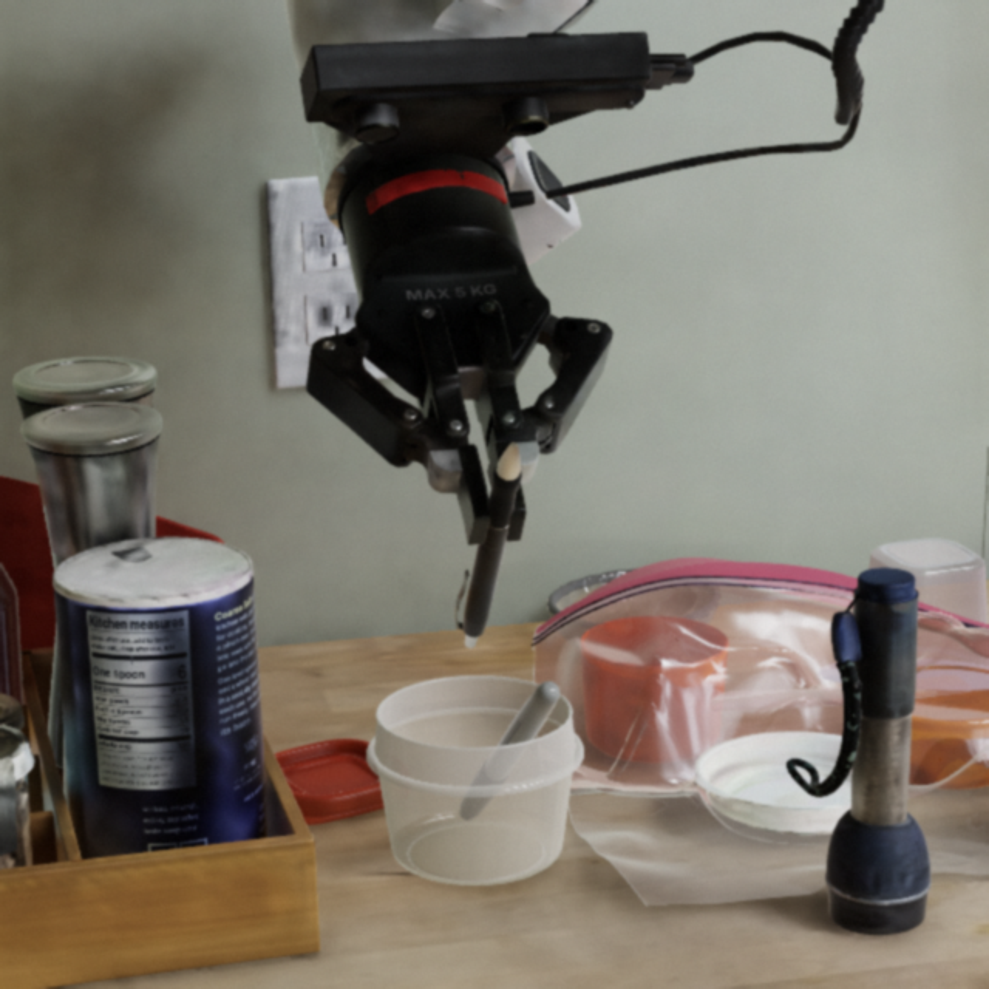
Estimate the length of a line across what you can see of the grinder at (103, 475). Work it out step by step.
True size ≈ 5.2 cm
Edge pixels: (43, 491), (157, 462)
Size in pixels = √((157 − 43)² + (491 − 462)²) = 118 px
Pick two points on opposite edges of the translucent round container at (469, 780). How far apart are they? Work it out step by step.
True size ≈ 8.4 cm
Edge pixels: (380, 780), (571, 780)
Size in pixels = 571 − 380 = 191 px
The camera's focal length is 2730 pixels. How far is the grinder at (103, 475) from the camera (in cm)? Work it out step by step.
Depth = focal length × true size ÷ size in pixels = 2730 × 5.2 ÷ 118 = 120.3 cm
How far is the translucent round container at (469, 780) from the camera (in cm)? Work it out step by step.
Depth = focal length × true size ÷ size in pixels = 2730 × 8.4 ÷ 191 = 120.1 cm
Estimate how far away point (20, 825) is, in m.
1.112
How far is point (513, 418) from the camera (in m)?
1.119
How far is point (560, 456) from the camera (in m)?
1.500
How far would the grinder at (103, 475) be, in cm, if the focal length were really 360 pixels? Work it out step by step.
Depth = focal length × true size ÷ size in pixels = 360 × 5.2 ÷ 118 = 15.9 cm
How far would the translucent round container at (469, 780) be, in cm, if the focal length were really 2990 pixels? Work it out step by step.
Depth = focal length × true size ÷ size in pixels = 2990 × 8.4 ÷ 191 = 131.5 cm
